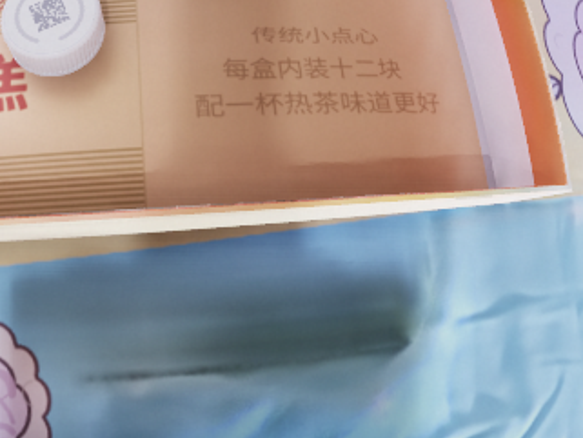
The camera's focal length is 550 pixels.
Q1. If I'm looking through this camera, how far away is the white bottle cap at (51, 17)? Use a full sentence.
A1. The camera is separated from the white bottle cap at (51, 17) by 13.6 centimeters.

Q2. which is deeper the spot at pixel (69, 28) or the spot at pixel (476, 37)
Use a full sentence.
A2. From the camera's viewpoint, the farther of the spot at pixel (69, 28) and the spot at pixel (476, 37) is the spot at pixel (476, 37).

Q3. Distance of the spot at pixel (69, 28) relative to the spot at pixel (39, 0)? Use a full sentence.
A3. The spot at pixel (39, 0) and the spot at pixel (69, 28) sit about 1.4 centimeters from each other.

